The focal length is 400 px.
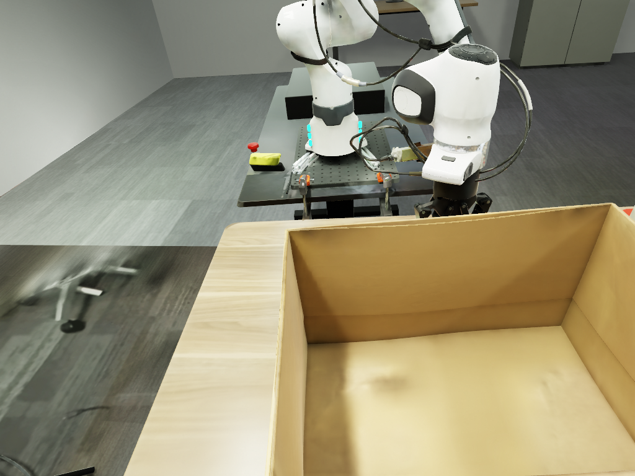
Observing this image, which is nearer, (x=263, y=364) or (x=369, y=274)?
(x=369, y=274)

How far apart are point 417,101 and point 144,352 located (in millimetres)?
1484

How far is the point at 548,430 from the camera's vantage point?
563 millimetres

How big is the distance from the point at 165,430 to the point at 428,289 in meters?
0.470

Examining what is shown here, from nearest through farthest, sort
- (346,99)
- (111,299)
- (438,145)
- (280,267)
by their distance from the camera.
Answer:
(438,145), (280,267), (346,99), (111,299)

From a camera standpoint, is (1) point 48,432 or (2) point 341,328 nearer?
(2) point 341,328

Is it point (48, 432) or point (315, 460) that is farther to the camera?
point (48, 432)

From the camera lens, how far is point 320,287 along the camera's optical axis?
2.103 feet

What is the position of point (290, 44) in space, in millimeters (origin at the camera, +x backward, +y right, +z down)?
(-991, -67, -482)

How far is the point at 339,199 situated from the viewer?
107.6 centimetres

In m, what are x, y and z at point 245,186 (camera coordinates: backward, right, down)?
(-1.151, -0.209, -0.150)

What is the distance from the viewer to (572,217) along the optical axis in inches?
22.40

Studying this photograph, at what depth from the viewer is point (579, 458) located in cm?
52.9

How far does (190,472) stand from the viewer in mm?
568

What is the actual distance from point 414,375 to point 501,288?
0.201 m

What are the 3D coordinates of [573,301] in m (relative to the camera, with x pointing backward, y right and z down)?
(-0.665, 0.428, 0.106)

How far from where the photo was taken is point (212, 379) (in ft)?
2.262

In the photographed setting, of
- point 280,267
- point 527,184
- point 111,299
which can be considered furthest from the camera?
point 527,184

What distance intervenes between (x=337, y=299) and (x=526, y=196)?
2081 millimetres

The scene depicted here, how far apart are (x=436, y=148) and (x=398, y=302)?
258 mm

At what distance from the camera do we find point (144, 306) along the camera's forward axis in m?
1.841

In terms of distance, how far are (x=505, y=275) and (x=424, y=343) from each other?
18.3cm

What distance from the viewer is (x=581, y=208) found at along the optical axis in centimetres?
56.1
